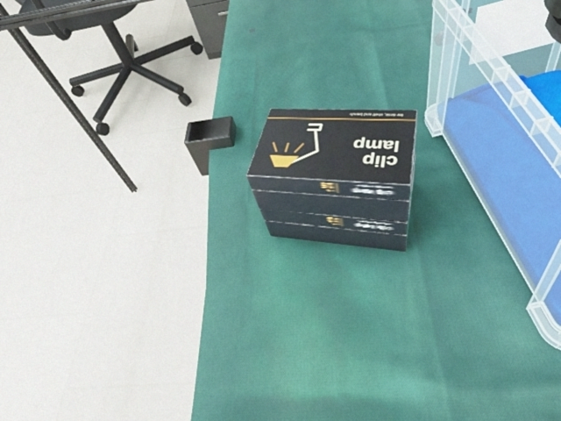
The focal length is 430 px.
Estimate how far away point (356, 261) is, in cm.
43.2
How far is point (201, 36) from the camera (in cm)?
189.5
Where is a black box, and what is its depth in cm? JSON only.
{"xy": [315, 158], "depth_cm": 38.4}
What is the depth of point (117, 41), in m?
1.788
